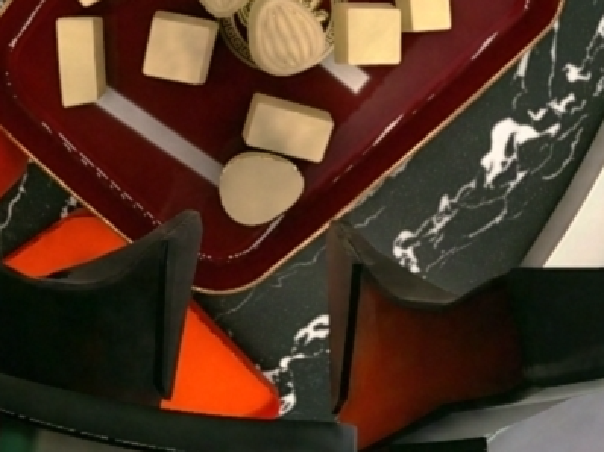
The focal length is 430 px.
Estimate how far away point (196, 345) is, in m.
0.243
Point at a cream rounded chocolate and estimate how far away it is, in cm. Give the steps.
Pixel: (242, 185)
Edges: (229, 214), (284, 159)
Apparent size = √((284 - 229)² + (214 - 159)²) = 78 px
Real size ≈ 3.4 cm
Distance = focal length × real size / apparent size = 430 × 3.4 / 78 = 18.7 cm
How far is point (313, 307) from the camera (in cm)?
24.0
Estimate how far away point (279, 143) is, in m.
0.179
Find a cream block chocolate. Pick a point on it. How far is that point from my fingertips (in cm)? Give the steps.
Where the fingertips would meet: at (266, 209), depth ≈ 14.4 cm
Cream block chocolate: at (273, 125), depth ≈ 17.5 cm
Ahead = object depth - fingertip depth = 17.5 - 14.4 = 3.1 cm
Right of the fingertips ≈ 0.2 cm
Down from the fingertips ≈ -3.3 cm
Total distance = √(ahead² + right² + down²) = √(3.1² + 0.2² + (-3.3)²) = 4.5 cm
